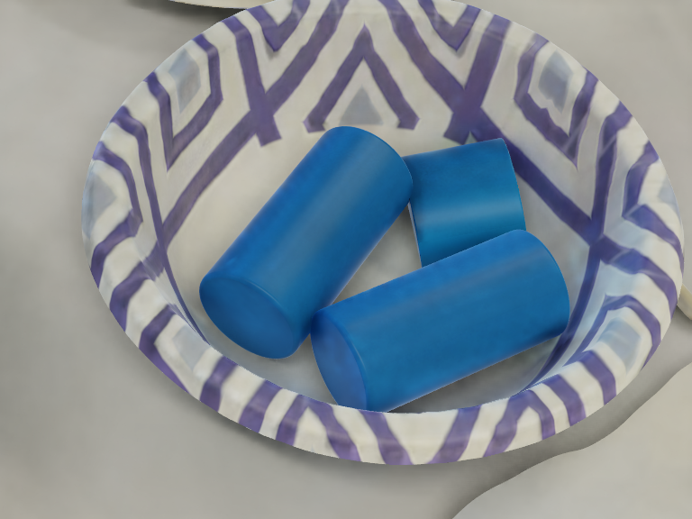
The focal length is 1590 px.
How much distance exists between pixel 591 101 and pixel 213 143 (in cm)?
10.2

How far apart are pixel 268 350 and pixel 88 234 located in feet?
0.18

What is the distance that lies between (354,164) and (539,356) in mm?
69

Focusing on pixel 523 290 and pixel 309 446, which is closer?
pixel 309 446

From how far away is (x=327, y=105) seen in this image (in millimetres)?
449

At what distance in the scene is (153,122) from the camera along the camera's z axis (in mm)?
410

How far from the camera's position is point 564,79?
43.0cm

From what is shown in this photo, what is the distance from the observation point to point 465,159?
43.0cm

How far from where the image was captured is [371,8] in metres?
0.44

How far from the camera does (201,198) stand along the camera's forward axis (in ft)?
1.41

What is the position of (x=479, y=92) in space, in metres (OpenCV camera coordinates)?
(0.037, -0.047, 0.444)

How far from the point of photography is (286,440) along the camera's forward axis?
14.03 inches

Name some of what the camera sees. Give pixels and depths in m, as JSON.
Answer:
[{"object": "blue cylinder", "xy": [249, 287], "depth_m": 0.386}]

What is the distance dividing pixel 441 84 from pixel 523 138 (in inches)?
1.09

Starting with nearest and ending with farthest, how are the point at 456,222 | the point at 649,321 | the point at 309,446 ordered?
the point at 309,446 → the point at 649,321 → the point at 456,222

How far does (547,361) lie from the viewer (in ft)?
1.33

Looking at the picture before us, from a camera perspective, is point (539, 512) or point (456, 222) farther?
point (456, 222)

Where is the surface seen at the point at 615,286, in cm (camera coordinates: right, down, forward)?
(6.8, 0.7, 39.8)
